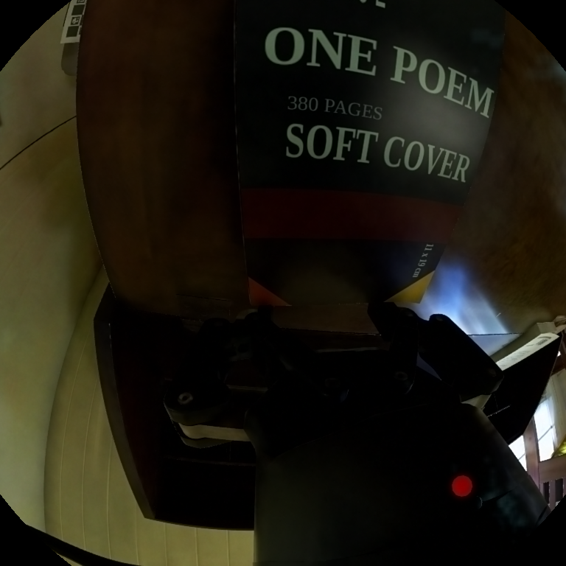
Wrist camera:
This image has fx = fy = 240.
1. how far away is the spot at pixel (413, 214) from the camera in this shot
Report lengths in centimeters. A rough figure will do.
10
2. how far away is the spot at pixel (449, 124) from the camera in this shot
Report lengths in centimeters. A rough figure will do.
7
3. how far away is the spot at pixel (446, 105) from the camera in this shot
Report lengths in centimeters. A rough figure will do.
6
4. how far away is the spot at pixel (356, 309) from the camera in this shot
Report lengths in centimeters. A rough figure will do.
19
